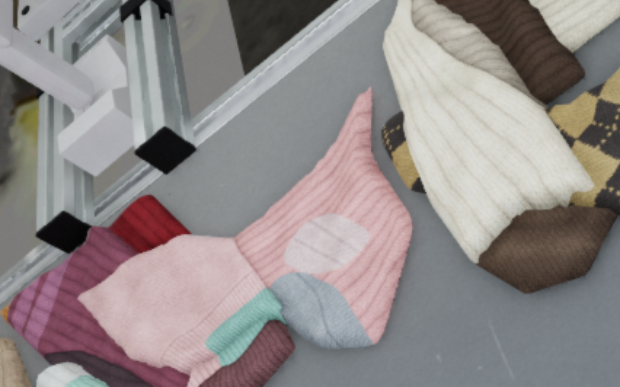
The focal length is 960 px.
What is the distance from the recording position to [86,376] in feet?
1.982

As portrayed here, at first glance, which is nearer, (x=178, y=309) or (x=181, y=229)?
(x=178, y=309)

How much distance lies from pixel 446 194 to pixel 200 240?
0.611ft

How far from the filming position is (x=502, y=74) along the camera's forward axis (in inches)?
19.10

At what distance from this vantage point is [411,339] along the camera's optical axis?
46.2 cm

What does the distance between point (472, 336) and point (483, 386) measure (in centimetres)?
2.6

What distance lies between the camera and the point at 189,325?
561 mm

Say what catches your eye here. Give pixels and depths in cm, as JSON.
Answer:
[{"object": "pink sock", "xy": [348, 271], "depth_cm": 50.1}, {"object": "white sock", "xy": [450, 69], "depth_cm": 52.6}]

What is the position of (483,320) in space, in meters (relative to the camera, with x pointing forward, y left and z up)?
(0.439, -0.080, -0.058)

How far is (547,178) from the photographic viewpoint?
431 mm

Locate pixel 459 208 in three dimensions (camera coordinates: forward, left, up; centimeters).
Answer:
(46.6, -7.3, -0.7)

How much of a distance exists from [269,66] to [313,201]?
0.143m

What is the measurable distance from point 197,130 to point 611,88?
12.91 inches

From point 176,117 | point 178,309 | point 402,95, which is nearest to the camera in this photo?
point 402,95

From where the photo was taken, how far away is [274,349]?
511 mm

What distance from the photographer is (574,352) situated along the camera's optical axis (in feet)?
1.314

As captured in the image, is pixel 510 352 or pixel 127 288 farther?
pixel 127 288

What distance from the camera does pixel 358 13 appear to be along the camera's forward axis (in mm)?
617
